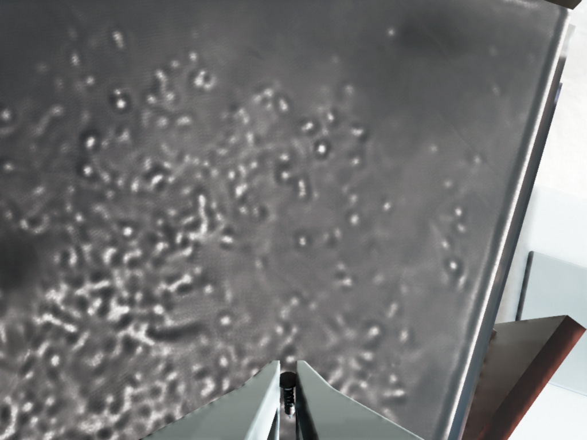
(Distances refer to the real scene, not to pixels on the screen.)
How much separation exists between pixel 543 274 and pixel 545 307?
0.176ft

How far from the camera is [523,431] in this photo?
1.864 feet

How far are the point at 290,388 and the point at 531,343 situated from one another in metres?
0.273

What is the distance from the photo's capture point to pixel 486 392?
302mm

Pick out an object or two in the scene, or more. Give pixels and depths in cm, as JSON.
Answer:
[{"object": "screw", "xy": [288, 388], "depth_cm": 11.1}]

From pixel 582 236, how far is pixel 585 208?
5.1cm

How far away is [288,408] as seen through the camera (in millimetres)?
117

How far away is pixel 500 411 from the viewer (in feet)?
0.880

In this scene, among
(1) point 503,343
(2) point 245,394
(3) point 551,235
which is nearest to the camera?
(2) point 245,394

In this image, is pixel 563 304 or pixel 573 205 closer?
pixel 563 304

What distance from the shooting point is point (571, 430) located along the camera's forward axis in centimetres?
56.9

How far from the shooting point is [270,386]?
8.4cm

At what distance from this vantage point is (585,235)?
63.0cm

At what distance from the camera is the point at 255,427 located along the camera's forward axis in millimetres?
62

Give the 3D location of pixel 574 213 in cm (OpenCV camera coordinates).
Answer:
(48.6, -1.1, 63.8)

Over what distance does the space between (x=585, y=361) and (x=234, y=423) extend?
72.8 cm

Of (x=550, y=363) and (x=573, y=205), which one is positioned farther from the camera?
(x=573, y=205)

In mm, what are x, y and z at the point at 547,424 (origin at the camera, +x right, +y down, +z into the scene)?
(393, 317, 570)
